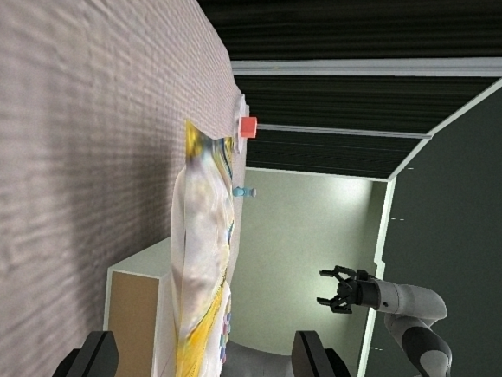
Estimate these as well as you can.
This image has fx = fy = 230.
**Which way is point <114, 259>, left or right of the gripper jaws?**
left

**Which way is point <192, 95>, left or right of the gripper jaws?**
left

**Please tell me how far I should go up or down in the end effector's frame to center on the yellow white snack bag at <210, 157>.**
up 5.3 centimeters

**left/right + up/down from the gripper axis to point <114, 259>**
left 7.0 centimeters; down 2.0 centimeters

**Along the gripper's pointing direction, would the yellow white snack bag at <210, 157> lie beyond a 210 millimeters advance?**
no

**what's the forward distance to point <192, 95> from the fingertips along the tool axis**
approx. 26.4 centimeters

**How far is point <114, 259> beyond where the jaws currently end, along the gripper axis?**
approx. 7.2 centimeters

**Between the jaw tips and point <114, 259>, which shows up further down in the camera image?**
the jaw tips

